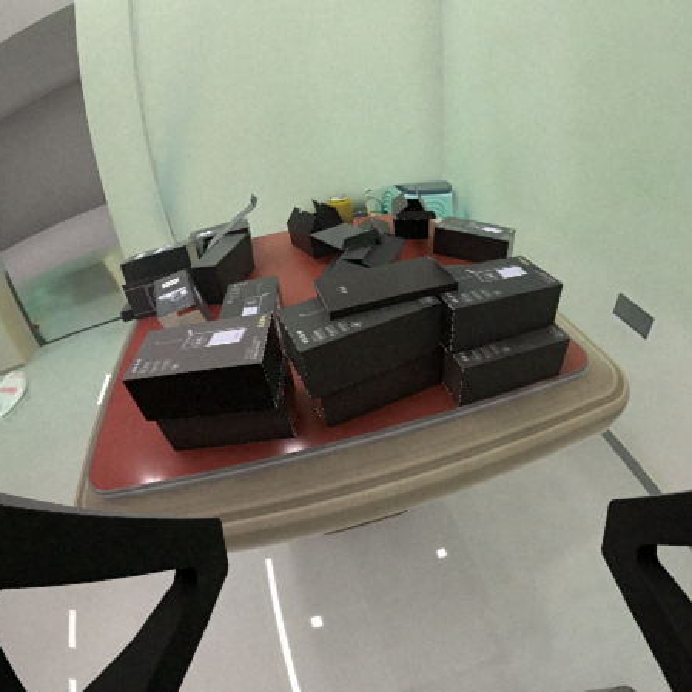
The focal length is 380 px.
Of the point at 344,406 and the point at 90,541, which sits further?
the point at 344,406

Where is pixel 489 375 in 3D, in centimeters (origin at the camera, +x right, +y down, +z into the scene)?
(18.6, 3.8, 46.3)

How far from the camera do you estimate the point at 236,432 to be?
0.464m

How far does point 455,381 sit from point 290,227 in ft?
2.222

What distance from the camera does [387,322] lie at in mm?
419

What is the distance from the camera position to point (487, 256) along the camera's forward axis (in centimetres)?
79.5

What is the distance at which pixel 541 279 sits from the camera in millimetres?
462

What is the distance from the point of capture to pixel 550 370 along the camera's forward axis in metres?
0.494

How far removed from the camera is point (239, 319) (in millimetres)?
457

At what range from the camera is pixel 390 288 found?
1.474ft

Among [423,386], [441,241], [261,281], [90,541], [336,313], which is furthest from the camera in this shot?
[441,241]

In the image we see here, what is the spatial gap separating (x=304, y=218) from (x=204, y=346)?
0.566 metres

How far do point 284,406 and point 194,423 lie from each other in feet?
0.401

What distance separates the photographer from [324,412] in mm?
465

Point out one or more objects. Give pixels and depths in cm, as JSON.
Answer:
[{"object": "flat black box", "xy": [336, 304], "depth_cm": 43.4}, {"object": "open black box", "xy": [413, 227], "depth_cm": 94.0}]

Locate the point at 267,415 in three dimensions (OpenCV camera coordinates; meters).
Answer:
(-0.097, 0.084, 0.450)

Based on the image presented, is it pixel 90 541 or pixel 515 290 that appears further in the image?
pixel 515 290

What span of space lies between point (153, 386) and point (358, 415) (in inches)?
10.34
